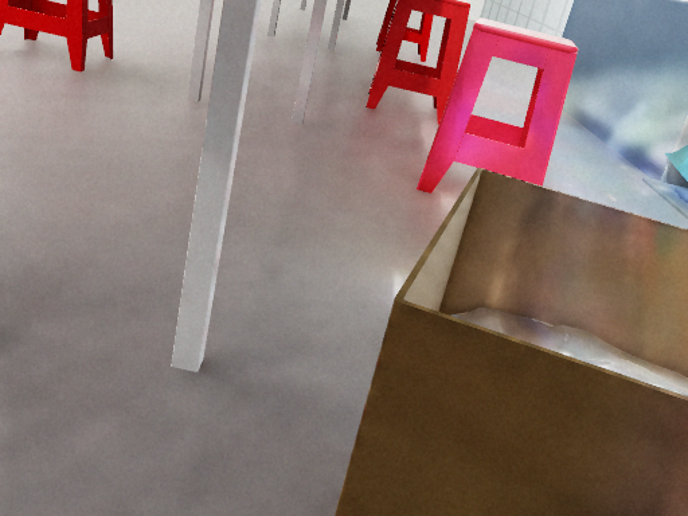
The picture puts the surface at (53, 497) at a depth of 789 mm.
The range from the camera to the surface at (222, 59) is 880 mm.
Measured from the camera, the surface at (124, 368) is 1028 mm away.
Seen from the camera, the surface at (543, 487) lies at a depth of 461 mm.
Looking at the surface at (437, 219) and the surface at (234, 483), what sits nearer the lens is the surface at (234, 483).
